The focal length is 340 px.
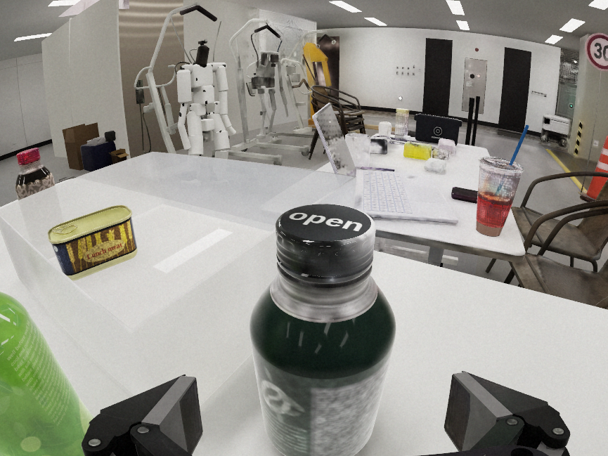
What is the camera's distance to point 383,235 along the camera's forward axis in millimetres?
678

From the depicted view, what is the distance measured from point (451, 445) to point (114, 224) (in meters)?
0.364

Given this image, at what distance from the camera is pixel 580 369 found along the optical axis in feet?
0.638

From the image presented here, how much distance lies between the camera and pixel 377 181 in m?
0.926

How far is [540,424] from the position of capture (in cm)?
7.0

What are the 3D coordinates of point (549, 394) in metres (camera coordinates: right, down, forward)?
(0.179, 0.120, 0.181)

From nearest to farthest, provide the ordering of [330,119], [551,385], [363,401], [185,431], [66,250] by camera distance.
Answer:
[185,431]
[363,401]
[551,385]
[66,250]
[330,119]

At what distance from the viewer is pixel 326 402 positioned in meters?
0.124

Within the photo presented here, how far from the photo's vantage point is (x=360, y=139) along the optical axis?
104.2cm

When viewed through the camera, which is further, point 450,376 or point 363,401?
point 450,376

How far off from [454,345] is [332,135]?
635 mm

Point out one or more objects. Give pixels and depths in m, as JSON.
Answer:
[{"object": "iced tea", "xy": [506, 183], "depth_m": 0.578}, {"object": "dark bottle", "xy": [306, 411], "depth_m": 0.128}, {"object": "laptop", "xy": [370, 192], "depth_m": 0.840}, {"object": "rectangular can", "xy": [69, 241], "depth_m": 0.295}, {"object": "yellow block", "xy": [424, 148], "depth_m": 1.211}]

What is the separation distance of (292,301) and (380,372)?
49mm

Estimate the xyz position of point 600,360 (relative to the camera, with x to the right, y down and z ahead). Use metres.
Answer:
(0.257, 0.112, 0.198)

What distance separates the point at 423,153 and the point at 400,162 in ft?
0.385

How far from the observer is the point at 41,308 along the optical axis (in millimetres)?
271

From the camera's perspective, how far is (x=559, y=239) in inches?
47.99

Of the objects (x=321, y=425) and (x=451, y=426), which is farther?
(x=321, y=425)
